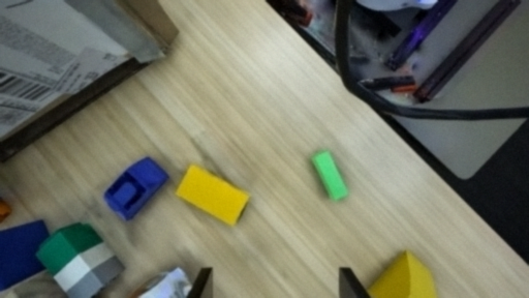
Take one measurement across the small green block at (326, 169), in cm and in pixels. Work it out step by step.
Physical span ≈ 5.0 cm
Opposite edges: (318, 152), (340, 198)
Span in the image = √((340 - 318)² + (198 - 152)²) = 51 px
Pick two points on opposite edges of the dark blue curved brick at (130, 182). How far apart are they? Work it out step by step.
Physical span ≈ 3.6 cm
Opposite edges: (121, 174), (148, 199)
Span in the image = √((148 - 121)² + (199 - 174)²) = 37 px
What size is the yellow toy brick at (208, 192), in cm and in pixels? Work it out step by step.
Physical span ≈ 6.3 cm
Opposite edges: (184, 179), (241, 210)
Span in the image = √((241 - 184)² + (210 - 179)²) = 65 px
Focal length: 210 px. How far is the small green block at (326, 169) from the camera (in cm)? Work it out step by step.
Distance from the camera = focal length · physical span / span in the image = 210 · 5.0 / 51 = 20.6 cm
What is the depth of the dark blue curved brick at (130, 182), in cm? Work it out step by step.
Distance from the camera = focal length · physical span / span in the image = 210 · 3.6 / 37 = 20.4 cm
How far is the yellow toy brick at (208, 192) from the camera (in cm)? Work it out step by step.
Distance from the camera = focal length · physical span / span in the image = 210 · 6.3 / 65 = 20.4 cm
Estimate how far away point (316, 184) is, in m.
0.229
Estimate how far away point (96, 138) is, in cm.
24.0
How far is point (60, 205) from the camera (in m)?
0.237
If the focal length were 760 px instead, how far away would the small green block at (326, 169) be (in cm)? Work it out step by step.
Distance from the camera = focal length · physical span / span in the image = 760 · 5.0 / 51 = 74.5 cm
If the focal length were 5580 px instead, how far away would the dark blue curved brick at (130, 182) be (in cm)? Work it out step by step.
Distance from the camera = focal length · physical span / span in the image = 5580 · 3.6 / 37 = 542.9 cm
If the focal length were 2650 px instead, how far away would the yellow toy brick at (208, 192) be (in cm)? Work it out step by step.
Distance from the camera = focal length · physical span / span in the image = 2650 · 6.3 / 65 = 256.8 cm
